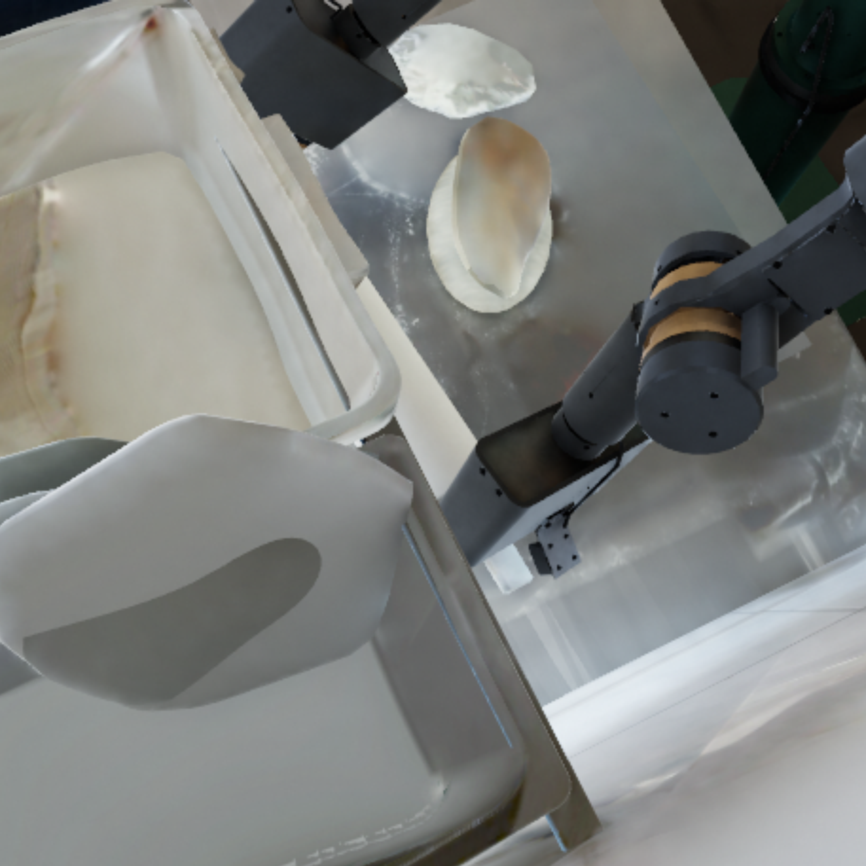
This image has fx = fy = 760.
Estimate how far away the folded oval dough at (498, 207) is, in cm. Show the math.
Physical span ~ 15.0 cm
Opposite edges: (485, 287), (512, 123)
Span in the image = sqrt((512 - 485)**2 + (287 - 123)**2) = 166 px
Depth = focal length * physical span / span in the image = 760 * 15.0 / 166 = 68.7 cm
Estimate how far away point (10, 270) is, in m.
0.336
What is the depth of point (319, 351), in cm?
30.4
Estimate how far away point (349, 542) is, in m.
0.284
